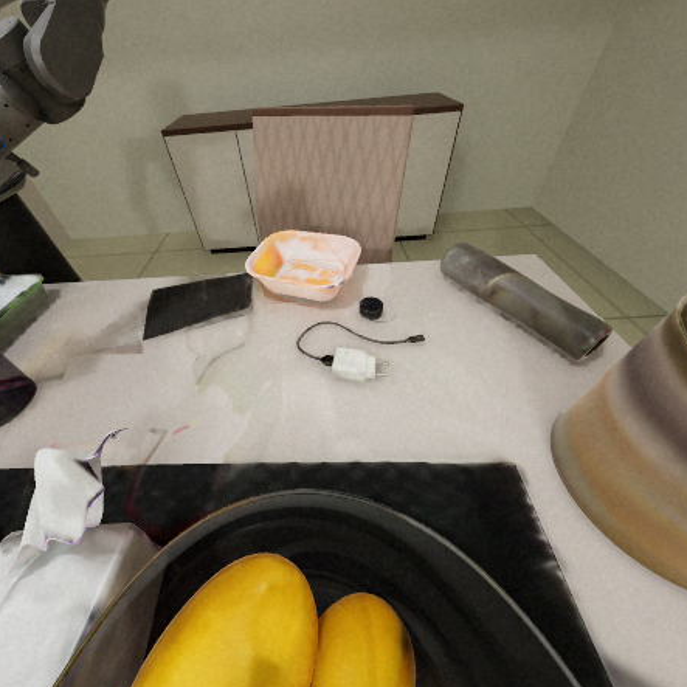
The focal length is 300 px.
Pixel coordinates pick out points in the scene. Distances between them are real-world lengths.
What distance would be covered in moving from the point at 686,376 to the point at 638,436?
0.063m

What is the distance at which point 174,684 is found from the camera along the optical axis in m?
0.181

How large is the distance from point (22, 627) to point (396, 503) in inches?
11.38

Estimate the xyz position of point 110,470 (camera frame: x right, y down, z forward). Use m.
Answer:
(-0.279, 0.133, 0.330)

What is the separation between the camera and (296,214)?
929mm

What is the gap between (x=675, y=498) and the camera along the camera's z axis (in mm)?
272

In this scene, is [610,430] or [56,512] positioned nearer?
[56,512]

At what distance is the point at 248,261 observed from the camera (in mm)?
485

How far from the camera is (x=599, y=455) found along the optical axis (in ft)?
1.041

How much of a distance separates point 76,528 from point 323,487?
0.213m

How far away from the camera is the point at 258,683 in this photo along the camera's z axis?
0.185m

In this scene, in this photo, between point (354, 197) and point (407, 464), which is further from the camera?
point (354, 197)

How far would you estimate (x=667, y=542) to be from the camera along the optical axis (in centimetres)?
29.9

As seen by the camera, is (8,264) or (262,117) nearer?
(8,264)

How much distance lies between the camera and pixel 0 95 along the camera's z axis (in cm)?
19.3

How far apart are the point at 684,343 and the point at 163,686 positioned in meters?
0.373

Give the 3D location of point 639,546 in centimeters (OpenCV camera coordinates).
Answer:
(22.9, 15.1, 32.2)
